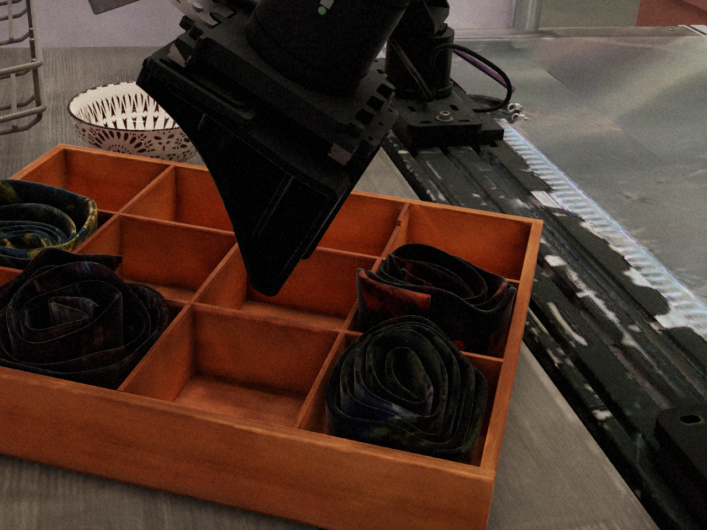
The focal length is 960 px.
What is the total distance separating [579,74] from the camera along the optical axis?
108.5cm

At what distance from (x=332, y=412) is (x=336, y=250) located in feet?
0.516

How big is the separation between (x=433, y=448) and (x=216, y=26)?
205mm

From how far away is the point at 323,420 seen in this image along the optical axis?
0.480 metres

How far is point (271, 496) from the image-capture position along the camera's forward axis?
44.0 cm

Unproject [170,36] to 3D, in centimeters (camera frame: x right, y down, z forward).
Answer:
(-22.3, -27.8, 117.0)

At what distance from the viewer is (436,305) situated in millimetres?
489

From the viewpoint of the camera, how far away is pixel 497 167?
2.740 ft

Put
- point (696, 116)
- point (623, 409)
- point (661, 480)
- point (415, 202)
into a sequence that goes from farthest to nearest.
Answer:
point (696, 116), point (415, 202), point (623, 409), point (661, 480)

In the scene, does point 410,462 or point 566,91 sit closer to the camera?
point 410,462

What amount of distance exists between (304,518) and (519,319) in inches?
6.31

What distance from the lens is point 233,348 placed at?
1.703ft

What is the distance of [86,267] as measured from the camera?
19.38 inches

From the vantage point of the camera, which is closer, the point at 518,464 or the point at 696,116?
the point at 518,464

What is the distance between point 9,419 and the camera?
46.0 cm

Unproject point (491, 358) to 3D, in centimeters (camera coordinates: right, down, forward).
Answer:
(6.9, 4.7, 48.4)

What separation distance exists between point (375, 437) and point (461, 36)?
33.92 inches
